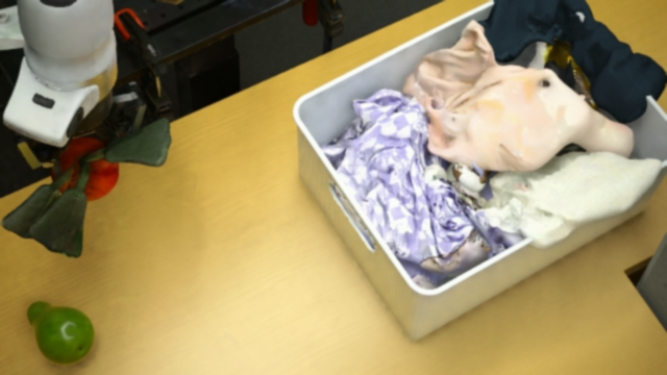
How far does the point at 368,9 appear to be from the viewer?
2.878 metres

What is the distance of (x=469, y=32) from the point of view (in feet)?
5.588

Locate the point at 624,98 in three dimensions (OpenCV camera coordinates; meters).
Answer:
(0.347, -0.106, 1.740)

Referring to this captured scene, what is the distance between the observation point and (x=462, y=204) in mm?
1721

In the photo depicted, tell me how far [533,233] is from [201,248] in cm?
41.6

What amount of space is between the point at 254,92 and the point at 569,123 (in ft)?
1.430

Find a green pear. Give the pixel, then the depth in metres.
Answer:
(70, 336), 1.660 metres

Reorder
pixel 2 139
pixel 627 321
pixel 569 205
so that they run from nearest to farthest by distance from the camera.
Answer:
1. pixel 569 205
2. pixel 627 321
3. pixel 2 139

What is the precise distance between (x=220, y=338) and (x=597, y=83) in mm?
546

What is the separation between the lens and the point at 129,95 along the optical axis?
1.530 m

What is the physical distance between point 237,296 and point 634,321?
48.2 cm

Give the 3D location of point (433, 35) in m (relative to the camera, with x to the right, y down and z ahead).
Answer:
(0.120, -0.183, 1.762)

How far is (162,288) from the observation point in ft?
5.783

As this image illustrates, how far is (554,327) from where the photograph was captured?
1.763 m

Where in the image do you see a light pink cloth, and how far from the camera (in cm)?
(511, 100), 169.9 cm

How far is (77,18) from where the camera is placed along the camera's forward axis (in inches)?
51.36

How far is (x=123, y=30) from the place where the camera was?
1.813 m

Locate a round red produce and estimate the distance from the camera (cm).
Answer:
(88, 163), 157.2 cm

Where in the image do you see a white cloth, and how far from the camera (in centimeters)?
[569,183], 167.5 centimeters

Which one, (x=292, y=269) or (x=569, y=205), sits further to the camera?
(x=292, y=269)

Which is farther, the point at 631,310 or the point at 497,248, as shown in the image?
the point at 631,310
